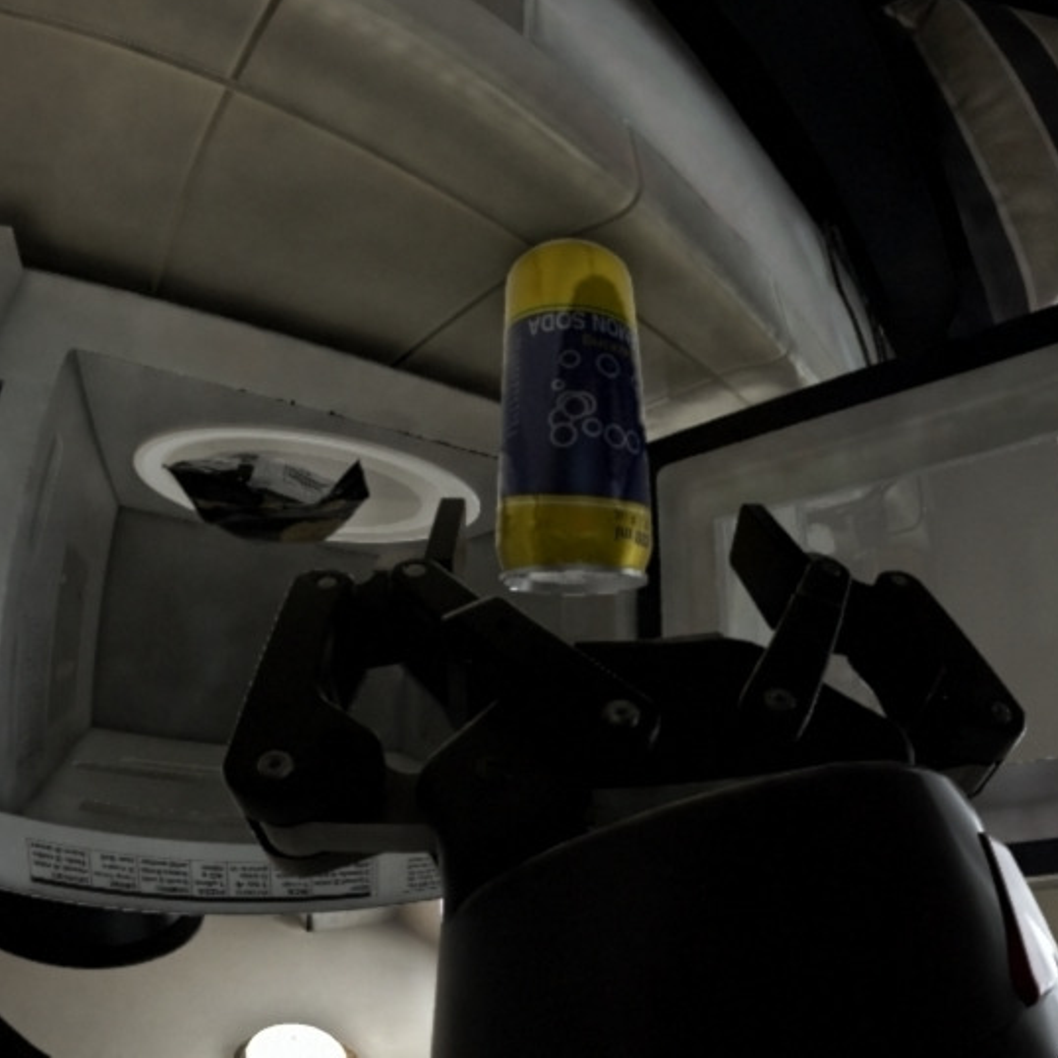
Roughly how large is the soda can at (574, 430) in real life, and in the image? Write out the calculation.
Real size ≈ 15.1 cm
Opposite edges: (574, 239), (574, 595)
Apparent size = 595 - 239 = 356 px
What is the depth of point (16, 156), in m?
0.140
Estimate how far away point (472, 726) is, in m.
0.078
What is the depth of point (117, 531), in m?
0.464
